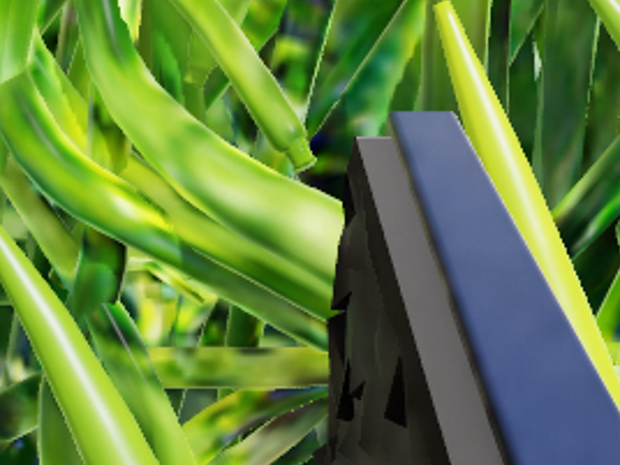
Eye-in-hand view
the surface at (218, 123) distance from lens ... 25.3 cm
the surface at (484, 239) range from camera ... 6.5 cm
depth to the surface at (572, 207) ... 21.5 cm
